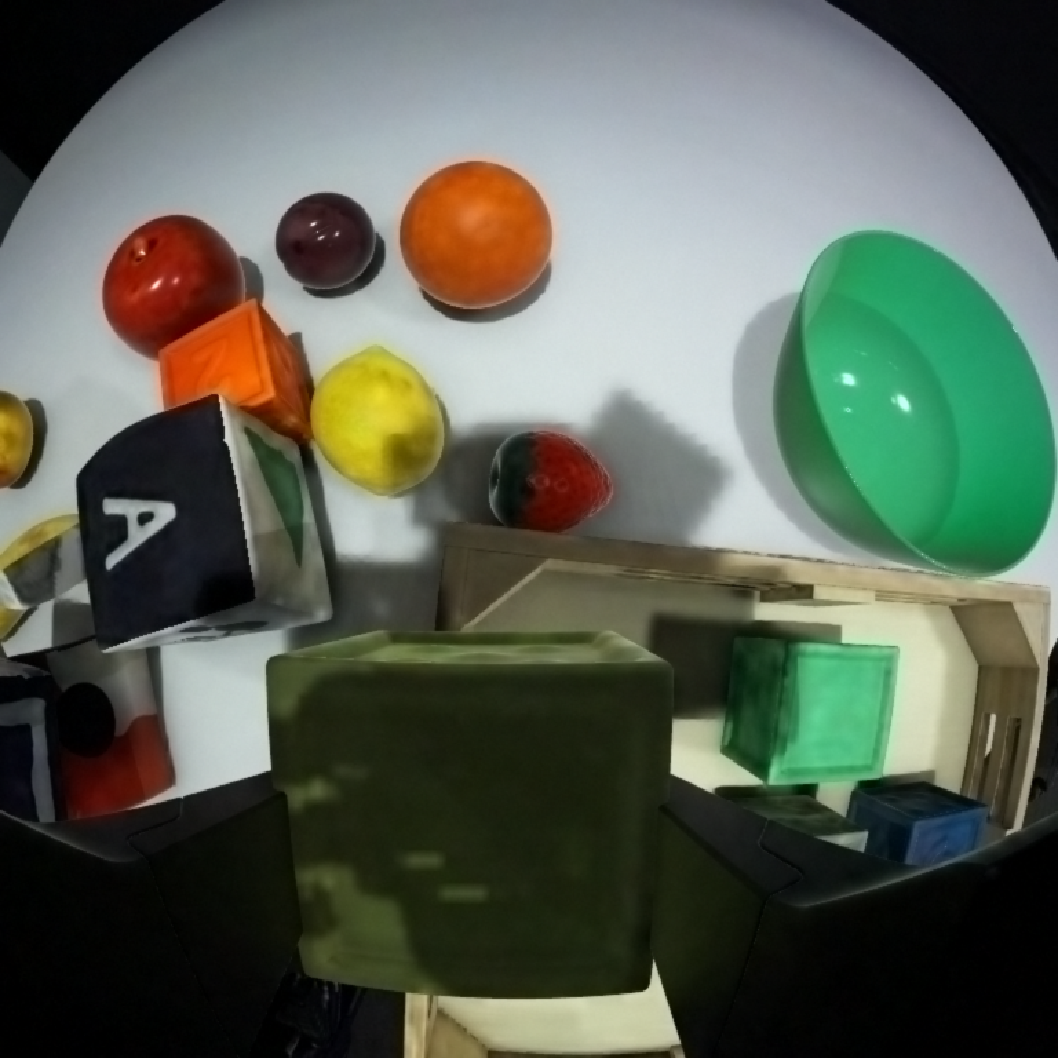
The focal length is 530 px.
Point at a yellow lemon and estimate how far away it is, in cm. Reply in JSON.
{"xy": [389, 452], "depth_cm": 19.6}
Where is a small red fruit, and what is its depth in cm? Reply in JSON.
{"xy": [536, 496], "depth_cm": 19.6}
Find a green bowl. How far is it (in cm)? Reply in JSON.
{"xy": [958, 424], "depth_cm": 21.7}
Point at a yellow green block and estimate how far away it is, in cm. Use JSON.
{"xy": [402, 841], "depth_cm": 6.3}
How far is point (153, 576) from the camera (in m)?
0.149
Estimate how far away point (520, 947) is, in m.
0.062
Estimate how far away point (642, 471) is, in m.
0.241
